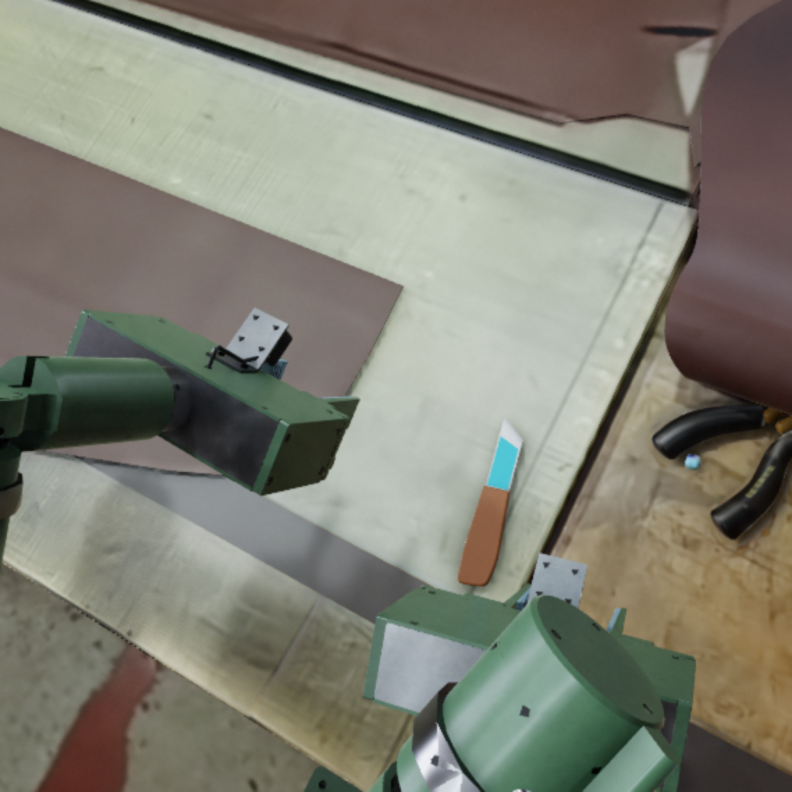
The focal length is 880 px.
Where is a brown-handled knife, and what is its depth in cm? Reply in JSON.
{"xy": [490, 512], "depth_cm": 73.1}
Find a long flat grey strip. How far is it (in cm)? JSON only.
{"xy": [373, 589], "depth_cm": 73.3}
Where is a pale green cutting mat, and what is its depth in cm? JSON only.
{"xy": [536, 238], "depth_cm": 82.8}
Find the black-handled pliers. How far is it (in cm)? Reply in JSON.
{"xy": [749, 508], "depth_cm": 70.2}
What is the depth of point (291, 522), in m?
0.768
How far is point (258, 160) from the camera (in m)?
0.927
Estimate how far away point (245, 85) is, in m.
0.970
